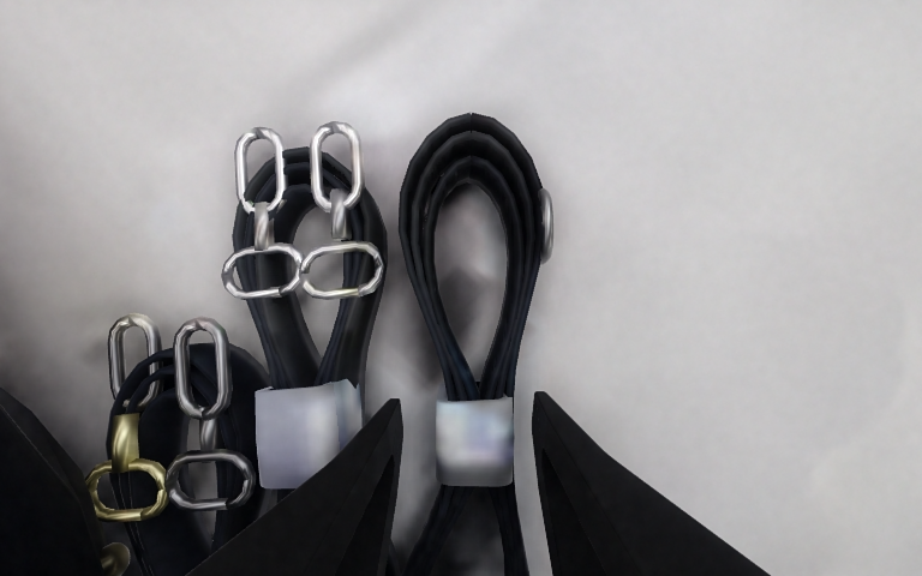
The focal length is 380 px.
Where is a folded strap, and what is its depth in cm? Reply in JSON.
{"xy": [508, 178], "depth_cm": 11.8}
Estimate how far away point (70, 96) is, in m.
0.137
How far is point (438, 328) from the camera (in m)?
0.110
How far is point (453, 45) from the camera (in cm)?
13.6
